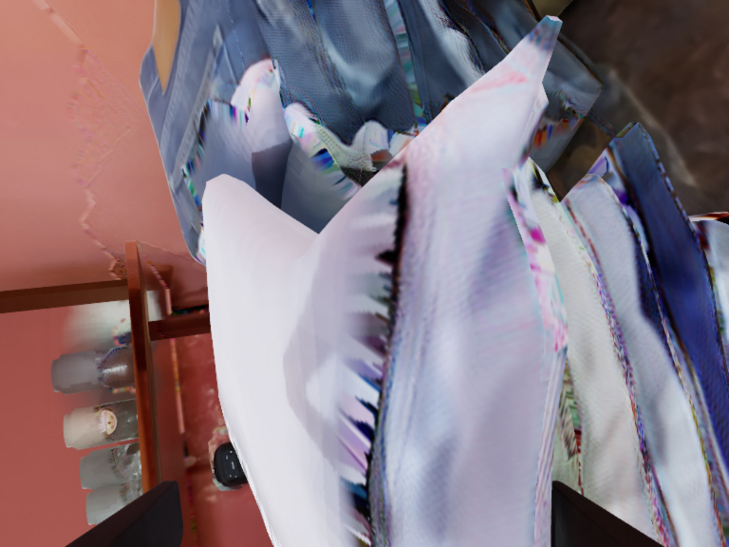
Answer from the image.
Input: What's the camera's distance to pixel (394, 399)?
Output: 4.0 inches.
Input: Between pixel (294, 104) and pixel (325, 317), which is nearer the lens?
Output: Pixel (325, 317).
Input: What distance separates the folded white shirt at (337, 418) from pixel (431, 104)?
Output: 9.4 inches.
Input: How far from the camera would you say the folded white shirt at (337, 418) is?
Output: 4.6 inches.
